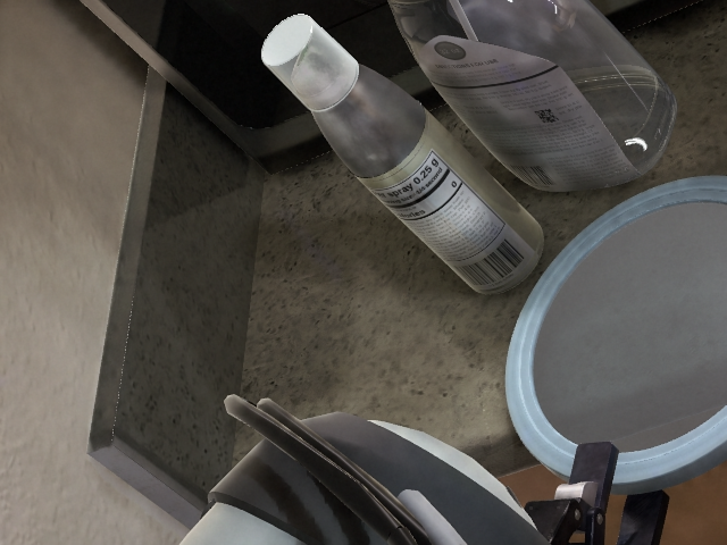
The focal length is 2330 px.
The depth of the clear spray bottle located at (502,65) is 1.24 m.
Along the camera's viewing axis, the bottle cap located at (306,57) is 1.19 m out.
The camera depth at the slim bottle located at (483,221) is 1.27 m.
From the viewpoint of this photo, the surface at (5,160) is 1.32 m away.
From the viewpoint of this photo, the surface at (374,153) is 1.23 m away.
